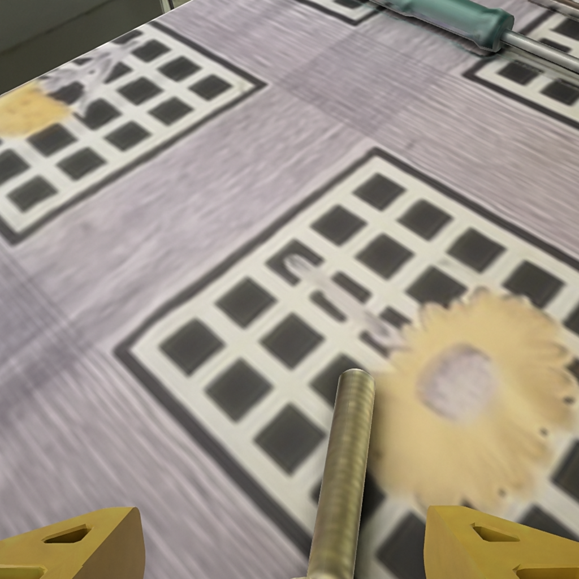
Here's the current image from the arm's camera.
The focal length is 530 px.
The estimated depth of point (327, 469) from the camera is 12 centimetres.
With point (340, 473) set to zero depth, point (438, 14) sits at 11 centimetres.
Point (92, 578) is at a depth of 7 centimetres.
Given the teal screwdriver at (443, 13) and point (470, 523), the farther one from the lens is the teal screwdriver at (443, 13).
